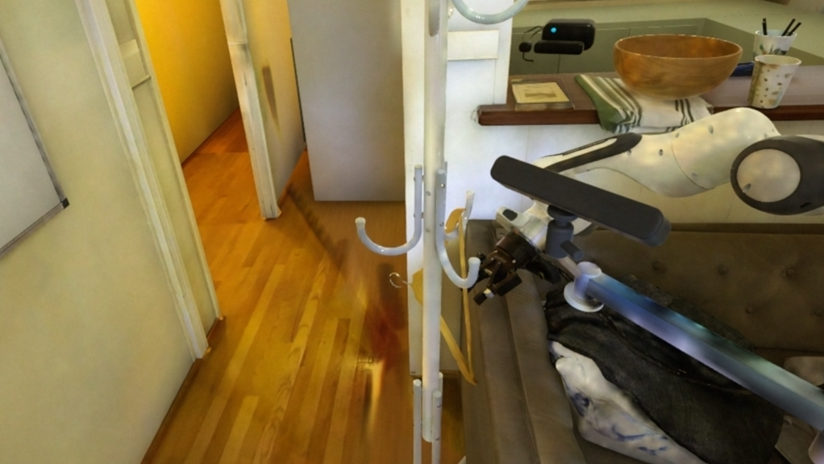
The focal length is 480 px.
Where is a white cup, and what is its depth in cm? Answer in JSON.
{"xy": [774, 74], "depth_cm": 113.5}
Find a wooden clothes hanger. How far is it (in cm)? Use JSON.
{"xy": [470, 373], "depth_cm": 112.9}
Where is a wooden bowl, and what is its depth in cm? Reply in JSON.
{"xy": [712, 64], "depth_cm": 111.5}
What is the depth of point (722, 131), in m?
0.71
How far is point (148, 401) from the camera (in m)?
1.65
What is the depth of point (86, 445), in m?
1.35
